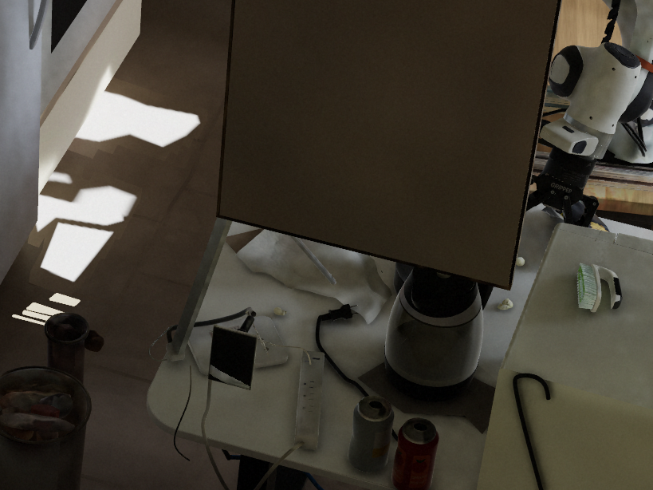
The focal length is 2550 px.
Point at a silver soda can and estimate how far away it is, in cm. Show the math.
Position in the image: (369, 456)
Endpoints: (365, 471), (376, 395)
Size in the image = sqrt((376 - 365)^2 + (471 - 395)^2) = 77 px
Physical size: about 12.8 cm
Distance from the camera = focal length * physical size / size in the image = 2550 * 12.8 / 77 = 423.9 cm
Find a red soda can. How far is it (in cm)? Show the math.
Position in the image: (416, 476)
Endpoints: (396, 451), (435, 458)
Size in the image = sqrt((435 - 396)^2 + (458 - 451)^2) = 40 px
Physical size: about 6.4 cm
Distance from the camera = focal length * physical size / size in the image = 2550 * 6.4 / 40 = 408.0 cm
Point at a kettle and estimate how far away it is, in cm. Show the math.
Position in the image: (451, 336)
Endpoints: (388, 324), (481, 347)
Size in the image = sqrt((481 - 388)^2 + (347 - 324)^2) = 96 px
Physical size: about 16.0 cm
Distance from the camera = focal length * physical size / size in the image = 2550 * 16.0 / 96 = 425.0 cm
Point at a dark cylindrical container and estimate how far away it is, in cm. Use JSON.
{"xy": [65, 342], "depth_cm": 471.6}
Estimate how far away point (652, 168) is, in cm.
472.2
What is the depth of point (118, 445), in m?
5.189
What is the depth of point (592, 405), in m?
3.885
